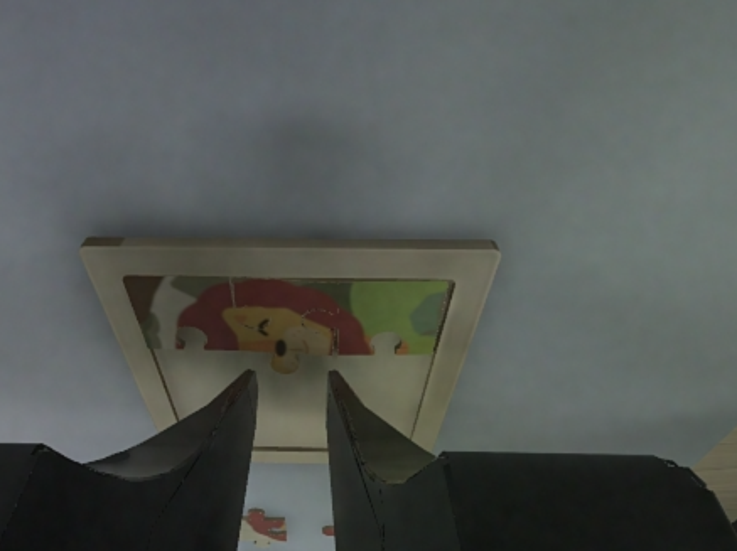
Input: How far to the left or right of where the gripper is pointing is the wooden lion puzzle tray seen at column 171, row 385? Give it in centimetres. Number only. Use signs: + is left.
Output: 4.3
Input: How much space is there between your fingertips and the lion mane puzzle tile seen at column 188, row 307? Give it in centimetres. Number only.
Output: 3.6
Input: lateral delta fingertips to point column 528, row 393
Give it in centimetres. Number only. Positive means left.
Output: -8.5
Input: Please tell me the depth of the lion face puzzle tile seen at column 287, row 324 as seen from the camera. Give it in centimetres. Number only.
Output: 13.8
Input: Would a 2 centimeters advance of the TCP along its approach vector fall short of point column 528, row 393? Reply YES or NO.
Output: NO
